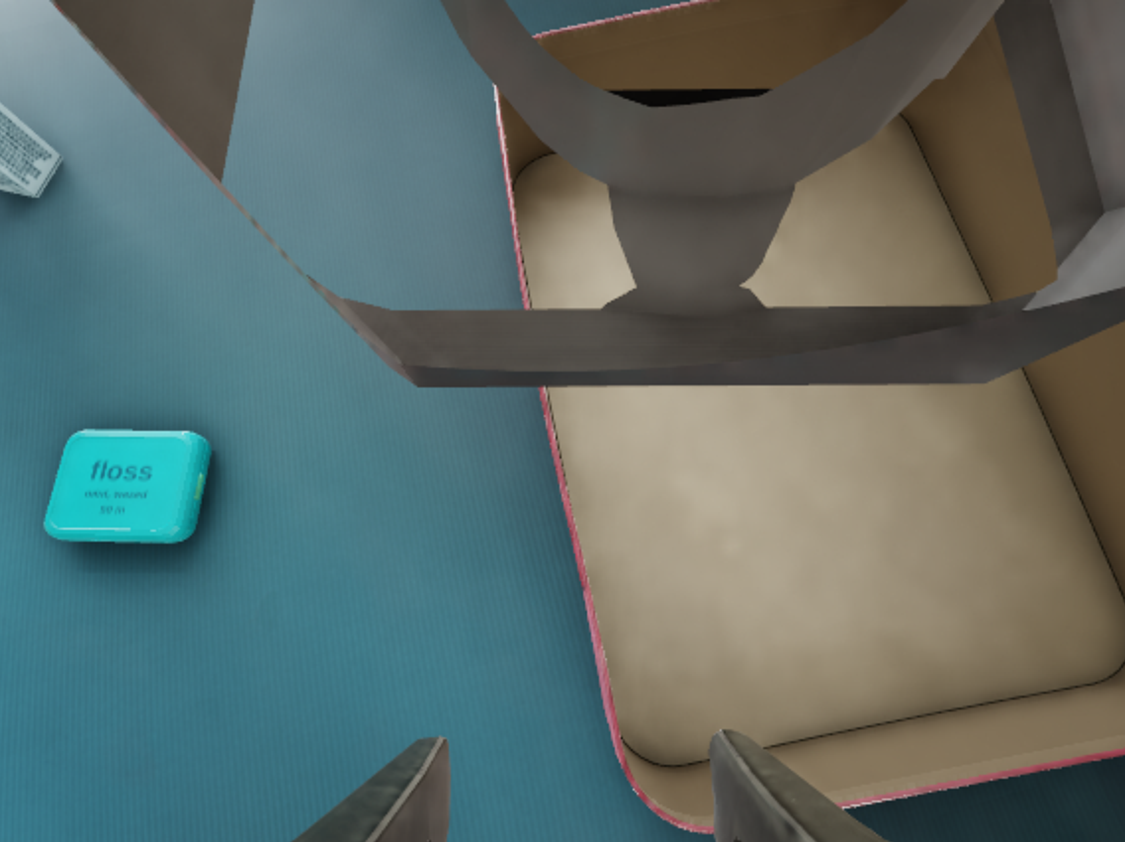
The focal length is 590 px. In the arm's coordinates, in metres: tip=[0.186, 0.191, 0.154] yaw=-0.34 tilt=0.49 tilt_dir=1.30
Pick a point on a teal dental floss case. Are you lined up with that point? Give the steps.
Teal dental floss case: at (125, 473)
Where the gripper would land: (582, 684)
Error right in the picture ~ -0.168 m
Error up in the picture ~ 0.072 m
Picture right, in the arm's axes = (cos(yaw), sin(yaw)) = (cos(-0.34), sin(-0.34)) = (0.943, -0.333)
Picture up, in the arm's axes = (-sin(yaw), cos(yaw)) = (0.333, 0.943)
Move = error right * picture right + error up * picture up = -0.168 * (0.943, -0.333) + 0.072 * (0.333, 0.943) = (-0.134, 0.124) m
Goal = tip + move = (0.186, 0.191) + (-0.134, 0.124) = (0.052, 0.315) m
Distance to move = sqrt((-0.134)**2 + 0.124**2) = 0.183 m
Lined up (within 0.02 m)? 0.183 >= 0.02, so no
